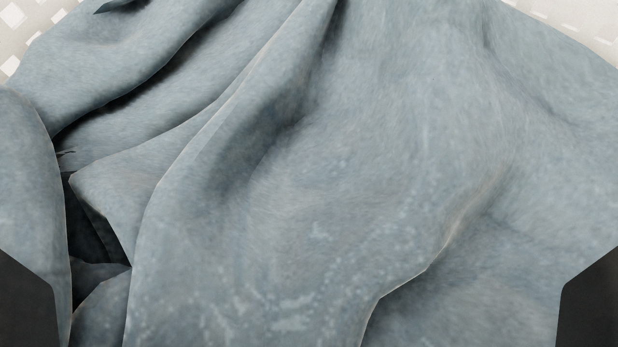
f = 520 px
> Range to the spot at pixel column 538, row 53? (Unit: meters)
That's 0.149 m.
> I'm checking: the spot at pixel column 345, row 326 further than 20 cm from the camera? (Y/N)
N.
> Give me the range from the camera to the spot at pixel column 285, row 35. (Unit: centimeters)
It's 14.4 cm away.
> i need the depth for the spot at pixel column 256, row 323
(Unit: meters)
0.095 m, roughly.
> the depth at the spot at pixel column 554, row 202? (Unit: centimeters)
13.5 cm, roughly.
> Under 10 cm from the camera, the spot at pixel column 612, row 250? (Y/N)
Y.
